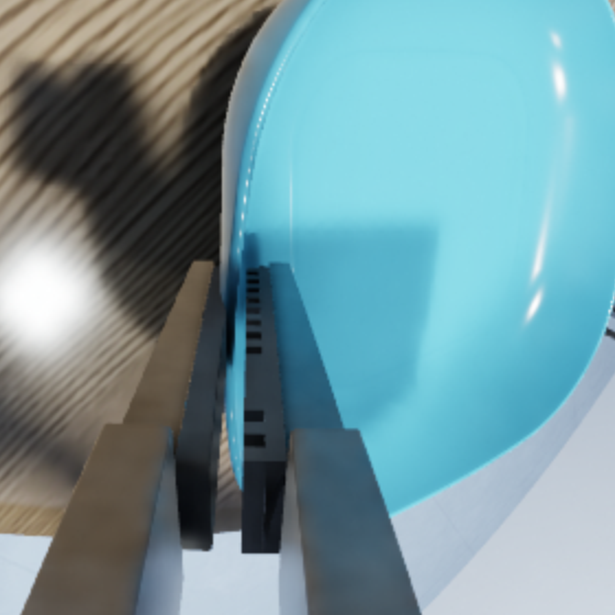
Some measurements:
From the look of it, pixel (596, 297) is 15.7 centimeters from the camera.
In camera coordinates, pixel (565, 88) has a depth of 13.8 centimeters.
Depth-wise, of pixel (273, 71) and pixel (163, 284), the nearer is pixel (273, 71).
